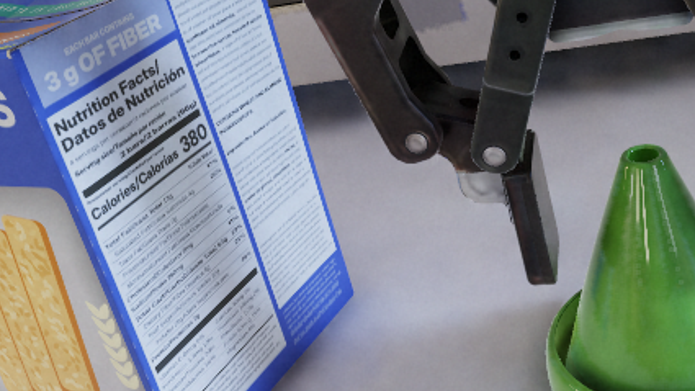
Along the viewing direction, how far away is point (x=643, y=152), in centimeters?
about 23.7 centimetres
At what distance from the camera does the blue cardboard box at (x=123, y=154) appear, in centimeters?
about 24.8 centimetres
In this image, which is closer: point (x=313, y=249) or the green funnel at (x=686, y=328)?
the green funnel at (x=686, y=328)
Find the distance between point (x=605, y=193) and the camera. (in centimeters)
about 35.7 centimetres
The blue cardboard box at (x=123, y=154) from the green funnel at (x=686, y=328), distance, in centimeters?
about 15.3 centimetres
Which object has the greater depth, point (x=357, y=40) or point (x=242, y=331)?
point (x=242, y=331)
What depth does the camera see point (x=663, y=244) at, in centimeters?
about 23.1 centimetres
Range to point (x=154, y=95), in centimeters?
about 25.6 centimetres
